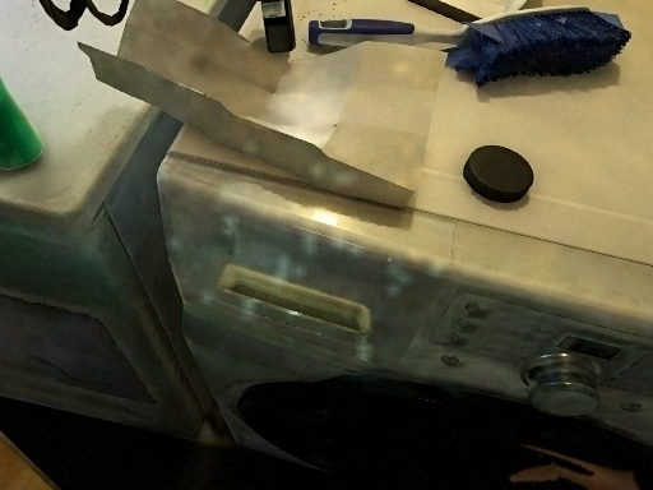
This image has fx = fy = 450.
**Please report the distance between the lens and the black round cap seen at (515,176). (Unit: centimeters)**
About 34.7 cm.

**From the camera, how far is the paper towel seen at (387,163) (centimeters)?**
About 31.4 cm.

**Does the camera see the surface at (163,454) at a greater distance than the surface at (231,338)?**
Yes.

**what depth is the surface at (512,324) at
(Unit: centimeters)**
About 33.1 cm.

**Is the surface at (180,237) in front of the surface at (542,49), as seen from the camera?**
Yes.

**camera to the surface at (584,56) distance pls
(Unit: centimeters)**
About 44.3 cm.

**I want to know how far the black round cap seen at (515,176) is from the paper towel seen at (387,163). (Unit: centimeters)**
About 10.8 cm.

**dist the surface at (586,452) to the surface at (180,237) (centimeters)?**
About 41.0 cm.

